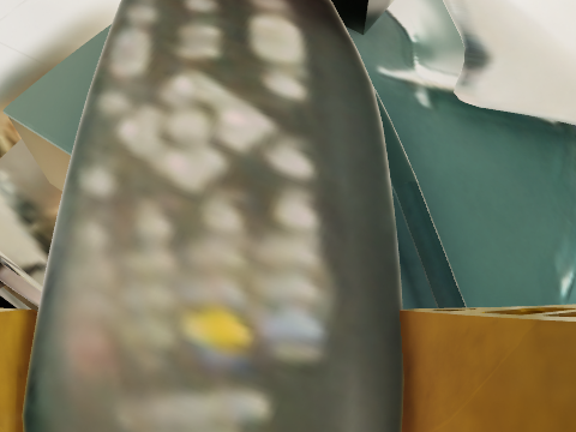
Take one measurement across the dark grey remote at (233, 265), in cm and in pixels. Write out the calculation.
Real size ≈ 5.8 cm
Edges: (51, 239), (401, 289)
Size in pixels = √((401 - 51)² + (289 - 239)²) = 354 px
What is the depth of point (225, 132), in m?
0.080
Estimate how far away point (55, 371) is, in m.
0.064
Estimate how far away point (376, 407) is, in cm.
6.3
